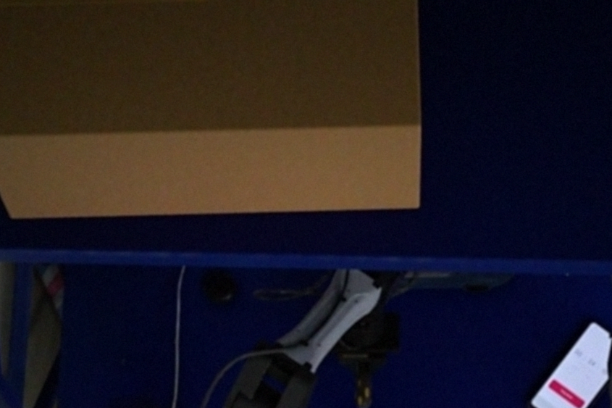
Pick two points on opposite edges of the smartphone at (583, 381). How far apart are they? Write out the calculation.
True span: about 7.9 cm
Edges: (557, 361), (600, 394)
Span in pixels = sqrt((600 - 557)^2 + (394 - 361)^2) = 54 px
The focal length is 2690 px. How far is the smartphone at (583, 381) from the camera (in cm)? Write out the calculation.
Distance from the camera = focal length * true span / span in pixels = 2690 * 7.9 / 54 = 393.5 cm
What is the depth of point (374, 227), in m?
2.889
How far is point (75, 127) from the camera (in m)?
2.644
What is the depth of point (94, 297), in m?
3.975
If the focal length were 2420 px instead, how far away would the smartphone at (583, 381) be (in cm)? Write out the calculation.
Distance from the camera = focal length * true span / span in pixels = 2420 * 7.9 / 54 = 354.0 cm
